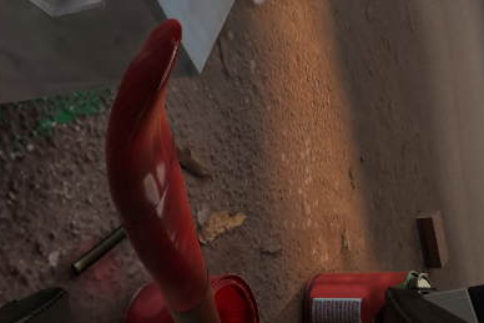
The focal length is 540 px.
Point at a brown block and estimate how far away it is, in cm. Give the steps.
Pixel: (432, 226)
Endpoints: (427, 210), (438, 267)
Span in pixels = √((438 − 427)² + (267 − 210)²) = 58 px
True span ≈ 11.1 cm
Depth = focal length × true span / span in pixels = 540 × 11.1 / 58 = 103.3 cm
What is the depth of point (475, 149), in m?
1.767
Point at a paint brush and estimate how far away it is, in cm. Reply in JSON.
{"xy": [154, 165], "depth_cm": 8.5}
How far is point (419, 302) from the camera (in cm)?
7.5
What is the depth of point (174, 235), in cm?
10.0
